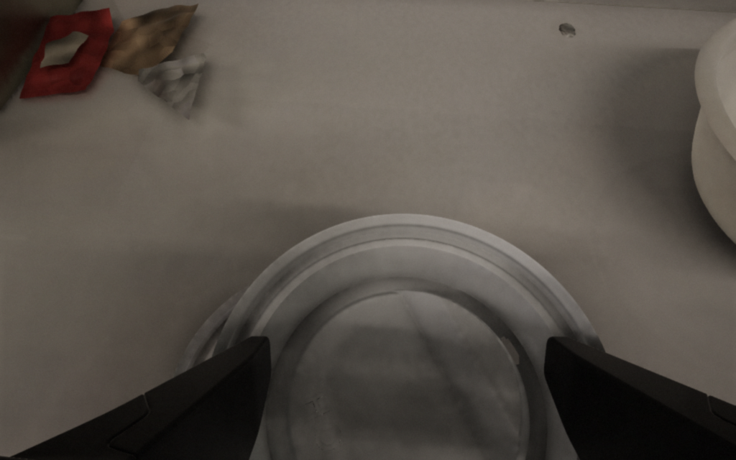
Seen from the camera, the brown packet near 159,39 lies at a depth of 26.5 centimetres.
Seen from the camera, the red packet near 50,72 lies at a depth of 25.2 centimetres.
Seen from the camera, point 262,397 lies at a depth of 9.9 centimetres.
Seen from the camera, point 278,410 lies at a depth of 11.6 centimetres.
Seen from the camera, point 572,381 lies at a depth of 9.2 centimetres.
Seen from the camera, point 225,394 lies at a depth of 7.9 centimetres.
